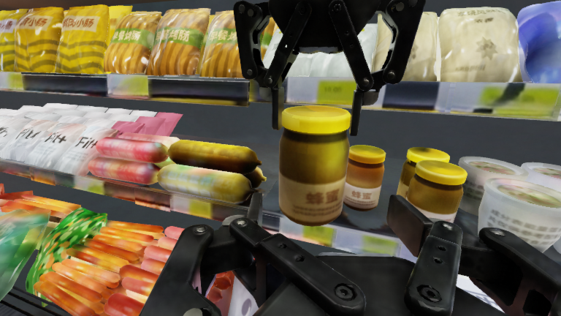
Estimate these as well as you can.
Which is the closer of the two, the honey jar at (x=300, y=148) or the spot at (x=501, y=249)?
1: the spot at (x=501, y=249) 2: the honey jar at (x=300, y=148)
1
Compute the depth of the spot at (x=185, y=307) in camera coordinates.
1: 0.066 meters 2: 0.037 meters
1
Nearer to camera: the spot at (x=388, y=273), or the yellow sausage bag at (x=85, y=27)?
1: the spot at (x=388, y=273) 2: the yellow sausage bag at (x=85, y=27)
1
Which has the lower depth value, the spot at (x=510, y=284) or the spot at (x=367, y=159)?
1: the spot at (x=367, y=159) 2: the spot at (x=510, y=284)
2
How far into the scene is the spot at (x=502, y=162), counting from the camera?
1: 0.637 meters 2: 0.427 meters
2
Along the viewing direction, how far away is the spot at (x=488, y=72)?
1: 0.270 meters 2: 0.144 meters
1
